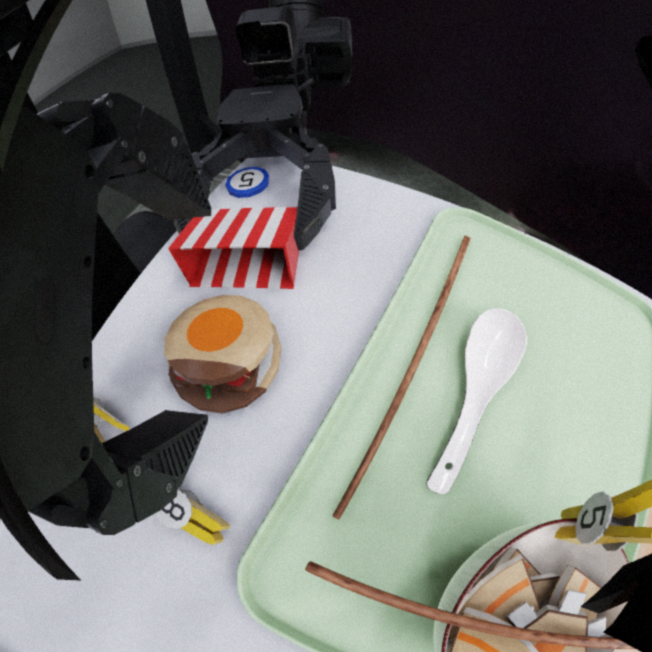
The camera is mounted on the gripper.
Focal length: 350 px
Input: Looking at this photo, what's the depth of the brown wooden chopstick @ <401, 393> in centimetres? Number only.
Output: 22.2
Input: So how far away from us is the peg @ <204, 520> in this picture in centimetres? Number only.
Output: 17.7
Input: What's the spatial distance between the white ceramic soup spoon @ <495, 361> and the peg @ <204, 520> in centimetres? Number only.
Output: 22.3
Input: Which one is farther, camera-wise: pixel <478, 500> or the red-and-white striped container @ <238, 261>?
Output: red-and-white striped container @ <238, 261>
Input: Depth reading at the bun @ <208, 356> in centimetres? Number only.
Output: 21.1
